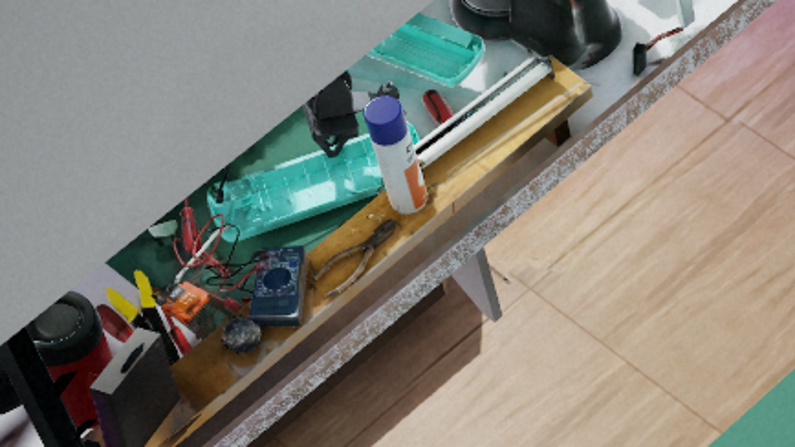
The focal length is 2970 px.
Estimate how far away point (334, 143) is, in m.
4.511
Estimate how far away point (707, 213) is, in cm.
563.1
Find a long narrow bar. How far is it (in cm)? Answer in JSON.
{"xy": [533, 74], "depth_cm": 445.0}
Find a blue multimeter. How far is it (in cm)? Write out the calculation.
Pixel: (279, 306)
Edge pixels: (254, 285), (305, 287)
Size in the image = √((305 - 254)² + (287 - 285)²) = 51 px
Real size ≈ 7.4 cm
Depth = focal length × real size / size in the image = 2970 × 7.4 / 51 = 430.9 cm
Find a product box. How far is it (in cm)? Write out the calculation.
Pixel: (121, 396)
Edge pixels: (102, 435), (166, 353)
Size in the image = √((166 - 102)² + (435 - 353)²) = 104 px
Real size ≈ 14.5 cm
Depth = focal length × real size / size in the image = 2970 × 14.5 / 104 = 414.1 cm
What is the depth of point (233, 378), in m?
4.233
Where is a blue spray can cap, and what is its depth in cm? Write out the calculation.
Pixel: (389, 121)
Edge pixels: (378, 97), (394, 144)
Size in the image = √((394 - 378)² + (144 - 97)²) = 50 px
Real size ≈ 7.1 cm
Depth = focal length × real size / size in the image = 2970 × 7.1 / 50 = 421.7 cm
